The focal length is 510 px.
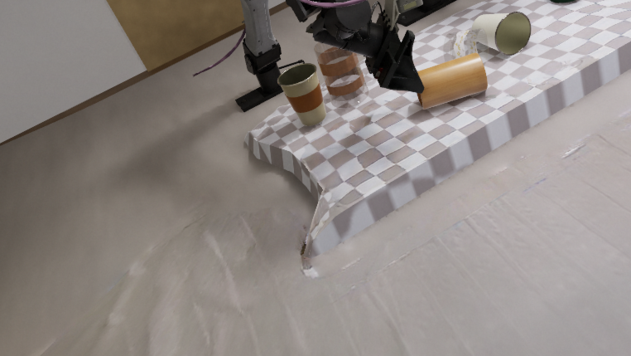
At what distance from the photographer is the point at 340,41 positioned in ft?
2.69

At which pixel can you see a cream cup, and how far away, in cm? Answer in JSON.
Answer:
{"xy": [506, 37], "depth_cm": 106.3}

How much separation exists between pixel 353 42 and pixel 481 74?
24.3cm

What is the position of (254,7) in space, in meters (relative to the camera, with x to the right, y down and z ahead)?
(-0.130, -0.364, 1.095)

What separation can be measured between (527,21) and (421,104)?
0.893 ft

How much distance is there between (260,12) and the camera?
111.6 centimetres

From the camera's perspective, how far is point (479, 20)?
3.464ft

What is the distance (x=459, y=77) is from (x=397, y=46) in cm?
12.7

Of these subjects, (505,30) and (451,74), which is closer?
(451,74)

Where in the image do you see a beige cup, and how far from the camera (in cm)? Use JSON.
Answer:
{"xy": [297, 77], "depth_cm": 106.0}

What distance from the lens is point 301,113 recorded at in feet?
3.41

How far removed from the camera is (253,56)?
1.23m

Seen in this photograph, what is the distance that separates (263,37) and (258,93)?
0.19 metres

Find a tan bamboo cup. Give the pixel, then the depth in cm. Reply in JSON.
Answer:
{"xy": [436, 87], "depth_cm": 92.0}

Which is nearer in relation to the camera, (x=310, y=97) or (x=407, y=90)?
(x=407, y=90)

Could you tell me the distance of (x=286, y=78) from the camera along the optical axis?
3.447 feet

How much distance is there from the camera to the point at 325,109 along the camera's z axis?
106.2 centimetres

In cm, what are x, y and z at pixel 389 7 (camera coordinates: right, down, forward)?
(12.1, -27.9, 83.7)

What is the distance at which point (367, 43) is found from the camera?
33.63 inches

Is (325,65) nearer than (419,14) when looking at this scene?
Yes
